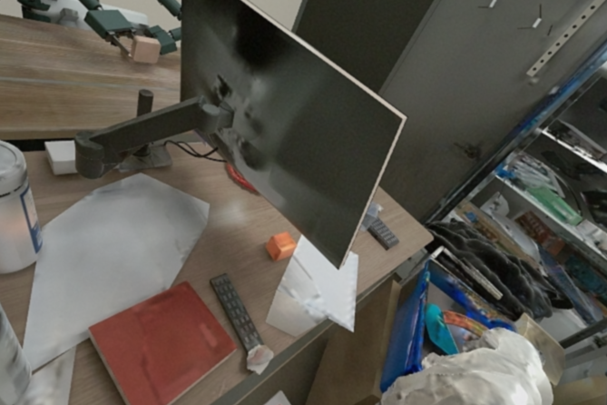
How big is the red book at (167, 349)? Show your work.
True size ~ 18.2 cm
Opposite edges: (141, 301), (189, 389)
Size in the image = sqrt((189 - 141)**2 + (389 - 301)**2) = 100 px
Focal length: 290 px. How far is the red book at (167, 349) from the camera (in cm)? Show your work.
Depth = focal length * true size / size in the image = 290 * 18.2 / 100 = 52.8 cm
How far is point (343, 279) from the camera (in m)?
0.861
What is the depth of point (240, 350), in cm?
60.1
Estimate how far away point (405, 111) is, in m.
2.372
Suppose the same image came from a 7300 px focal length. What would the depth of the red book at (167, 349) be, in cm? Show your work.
Depth = focal length * true size / size in the image = 7300 * 18.2 / 100 = 1328.6 cm
